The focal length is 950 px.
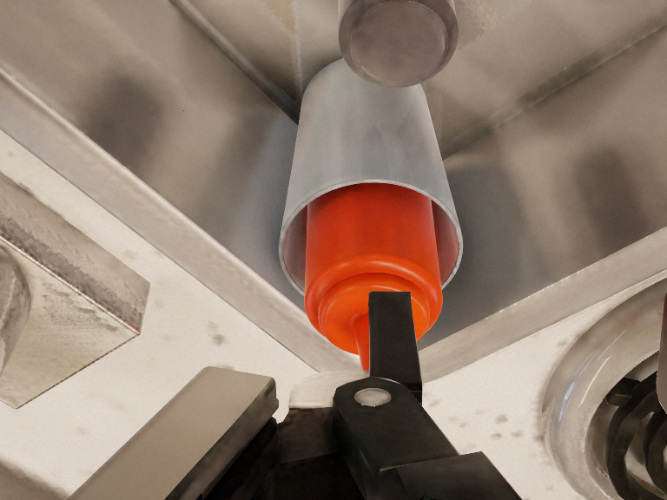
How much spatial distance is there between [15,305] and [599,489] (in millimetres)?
191

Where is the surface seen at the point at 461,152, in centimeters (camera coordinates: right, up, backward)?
(4.1, 3.1, -30.1)

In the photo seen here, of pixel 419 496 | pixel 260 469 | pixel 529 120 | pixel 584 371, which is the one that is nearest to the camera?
pixel 419 496

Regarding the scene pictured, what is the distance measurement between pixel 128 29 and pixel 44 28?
0.029m

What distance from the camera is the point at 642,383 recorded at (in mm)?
264

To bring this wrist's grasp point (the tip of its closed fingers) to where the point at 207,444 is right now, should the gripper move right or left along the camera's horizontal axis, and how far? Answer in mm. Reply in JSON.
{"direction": "left", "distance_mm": 49}

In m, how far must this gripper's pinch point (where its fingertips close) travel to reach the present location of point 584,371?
0.106

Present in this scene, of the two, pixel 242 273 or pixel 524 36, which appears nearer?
pixel 242 273

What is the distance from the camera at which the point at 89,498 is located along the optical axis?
0.094 meters

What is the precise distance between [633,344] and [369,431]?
162mm

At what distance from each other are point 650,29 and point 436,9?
94 mm

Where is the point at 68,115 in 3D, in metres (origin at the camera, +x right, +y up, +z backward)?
(-0.061, 0.031, -0.218)

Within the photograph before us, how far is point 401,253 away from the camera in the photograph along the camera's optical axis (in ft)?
0.736

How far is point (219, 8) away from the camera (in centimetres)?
27.1

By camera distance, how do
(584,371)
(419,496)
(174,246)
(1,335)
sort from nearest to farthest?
1. (419,496)
2. (1,335)
3. (174,246)
4. (584,371)

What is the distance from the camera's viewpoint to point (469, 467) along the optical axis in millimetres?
98

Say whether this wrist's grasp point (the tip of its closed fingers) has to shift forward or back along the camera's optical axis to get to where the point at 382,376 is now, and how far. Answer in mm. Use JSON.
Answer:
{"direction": "back", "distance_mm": 35}

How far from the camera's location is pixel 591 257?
0.250 m

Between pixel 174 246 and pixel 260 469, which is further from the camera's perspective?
pixel 174 246

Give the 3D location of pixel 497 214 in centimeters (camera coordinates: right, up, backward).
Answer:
(4.8, 1.0, -27.9)

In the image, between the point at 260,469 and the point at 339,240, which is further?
the point at 339,240

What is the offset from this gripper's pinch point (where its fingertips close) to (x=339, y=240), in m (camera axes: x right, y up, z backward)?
(-0.034, 0.016, -0.060)

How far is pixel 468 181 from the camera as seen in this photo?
11.53 inches

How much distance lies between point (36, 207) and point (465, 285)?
0.394ft

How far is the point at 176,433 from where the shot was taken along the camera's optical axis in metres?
0.106

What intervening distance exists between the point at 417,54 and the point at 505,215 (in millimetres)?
74

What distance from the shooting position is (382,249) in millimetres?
224
